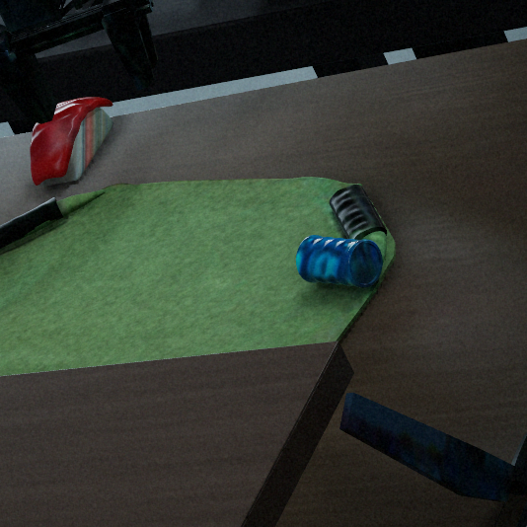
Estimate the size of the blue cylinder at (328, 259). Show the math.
Actual size ≈ 4.1 cm
Endpoints: (296, 257), (382, 265)
Size in the image = √((382 − 296)² + (265 − 257)²) = 86 px
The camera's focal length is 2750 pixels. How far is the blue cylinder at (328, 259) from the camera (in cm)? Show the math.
Depth = focal length × actual size ÷ size in the image = 2750 × 4.1 ÷ 86 = 131.1 cm
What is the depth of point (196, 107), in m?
1.505
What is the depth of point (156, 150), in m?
1.482
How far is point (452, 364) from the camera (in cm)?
118.5
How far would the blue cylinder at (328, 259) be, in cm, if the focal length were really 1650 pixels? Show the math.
Depth = focal length × actual size ÷ size in the image = 1650 × 4.1 ÷ 86 = 78.7 cm
